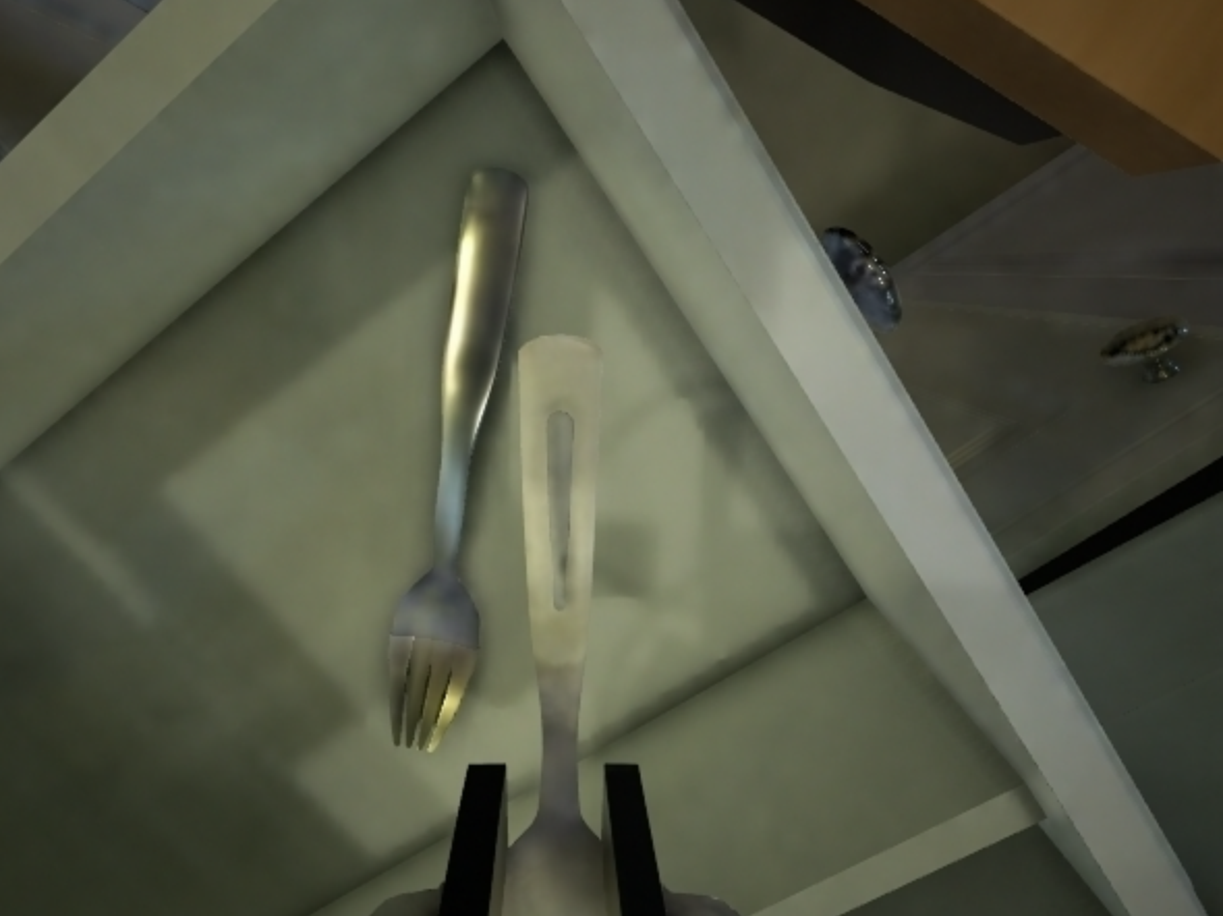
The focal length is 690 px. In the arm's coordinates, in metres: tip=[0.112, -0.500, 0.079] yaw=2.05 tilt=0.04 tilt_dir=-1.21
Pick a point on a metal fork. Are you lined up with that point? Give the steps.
Metal fork: pixel (423, 612)
Spot straight below the gripper: (571, 557)
Gap right in the image ≈ -0.055 m
Gap up in the image ≈ -0.022 m
Image right, in the arm's axes = (cos(yaw), sin(yaw)) = (cos(2.05), sin(2.05)) = (-0.461, 0.887)
Image up, in the arm's axes = (-sin(yaw), cos(yaw)) = (-0.887, -0.461)
Move = gap right × image right + gap up × image up = -0.055 × (-0.461, 0.887) + (-0.022) × (-0.887, -0.461) = (0.045, -0.039) m
New position = tip + move = (0.112, -0.500) + (0.045, -0.039) = (0.157, -0.539) m
Distance to move = √(0.045² + (-0.039)²) = 0.060 m
Lined up (within 0.02 m)? 0.060 ≥ 0.02, so no
